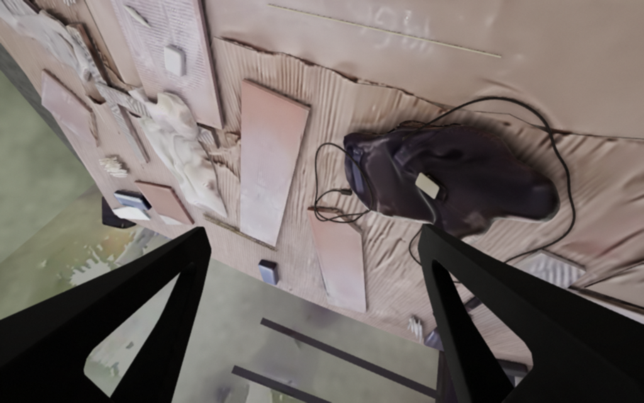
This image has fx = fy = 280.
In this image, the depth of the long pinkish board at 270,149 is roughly 50 cm.
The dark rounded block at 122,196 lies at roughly 91 cm from the camera.
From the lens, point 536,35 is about 29 cm away.
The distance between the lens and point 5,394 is 4 cm.
